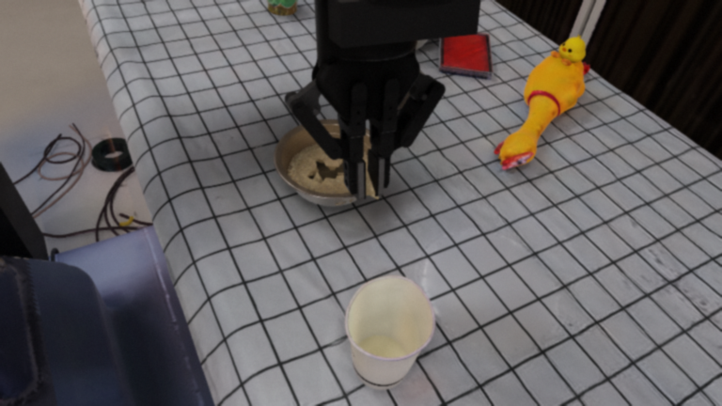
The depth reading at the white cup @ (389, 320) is forty-seven centimetres.
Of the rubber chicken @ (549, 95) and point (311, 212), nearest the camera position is point (311, 212).
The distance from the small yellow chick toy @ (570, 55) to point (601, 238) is twenty-eight centimetres.
